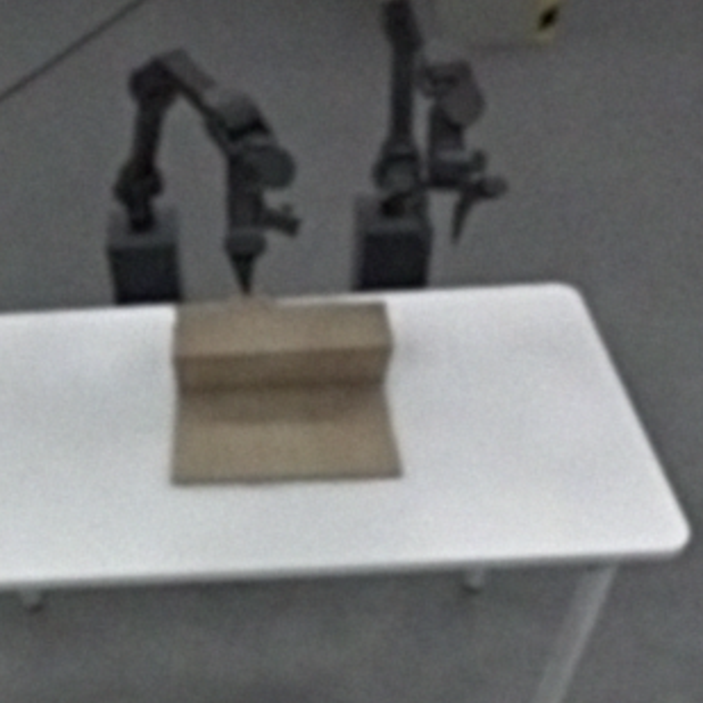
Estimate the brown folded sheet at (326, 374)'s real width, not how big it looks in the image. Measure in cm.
33 cm
